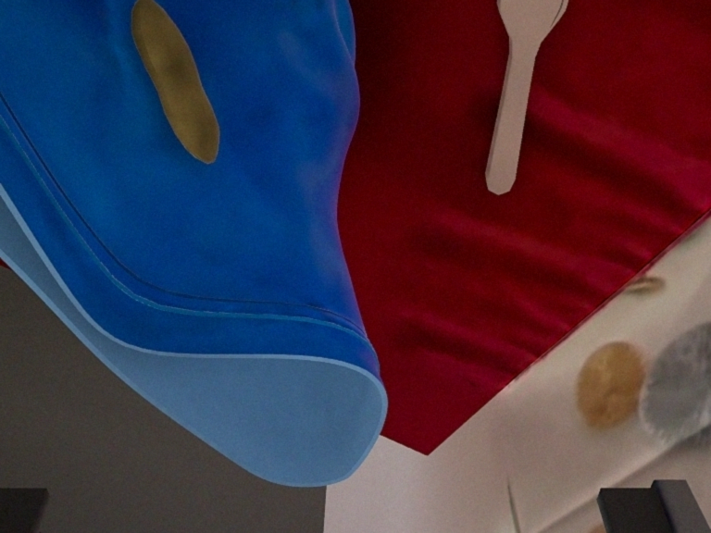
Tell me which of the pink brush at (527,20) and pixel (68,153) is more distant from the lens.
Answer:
the pink brush at (527,20)
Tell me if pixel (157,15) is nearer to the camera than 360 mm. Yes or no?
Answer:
yes
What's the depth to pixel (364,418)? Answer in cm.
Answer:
approx. 18.2 cm
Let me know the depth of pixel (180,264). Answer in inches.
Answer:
approx. 6.8 in
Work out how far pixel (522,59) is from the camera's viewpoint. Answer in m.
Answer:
approx. 0.361 m
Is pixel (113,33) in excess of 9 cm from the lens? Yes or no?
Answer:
yes
